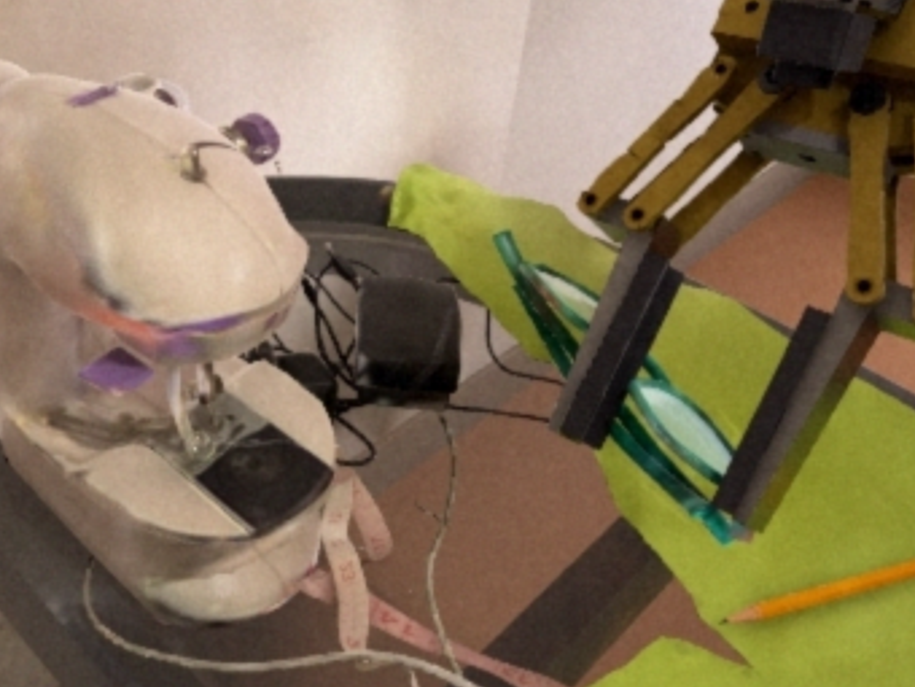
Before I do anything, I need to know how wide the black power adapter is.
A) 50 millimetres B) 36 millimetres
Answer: A
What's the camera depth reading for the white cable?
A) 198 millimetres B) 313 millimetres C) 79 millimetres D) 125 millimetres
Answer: B
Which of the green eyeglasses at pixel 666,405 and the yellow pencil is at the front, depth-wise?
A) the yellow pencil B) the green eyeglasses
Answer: B
